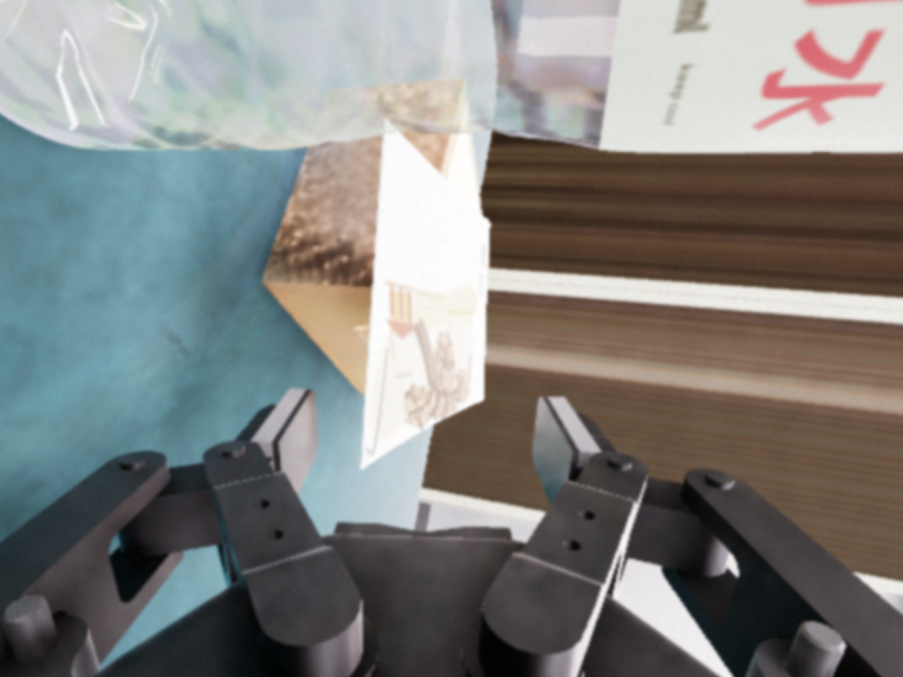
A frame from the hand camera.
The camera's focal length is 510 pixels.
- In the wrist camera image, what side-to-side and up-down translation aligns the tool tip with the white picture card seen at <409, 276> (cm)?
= left 0.6; up 4.1
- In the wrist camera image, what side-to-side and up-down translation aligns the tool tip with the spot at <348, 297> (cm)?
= left 2.8; up 3.0
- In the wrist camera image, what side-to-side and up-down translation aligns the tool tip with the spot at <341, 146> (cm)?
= left 3.4; up 8.2
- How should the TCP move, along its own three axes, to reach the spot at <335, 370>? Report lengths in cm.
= left 4.6; down 1.8; forward 9.9
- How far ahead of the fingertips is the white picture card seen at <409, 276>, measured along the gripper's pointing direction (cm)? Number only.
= 2.2
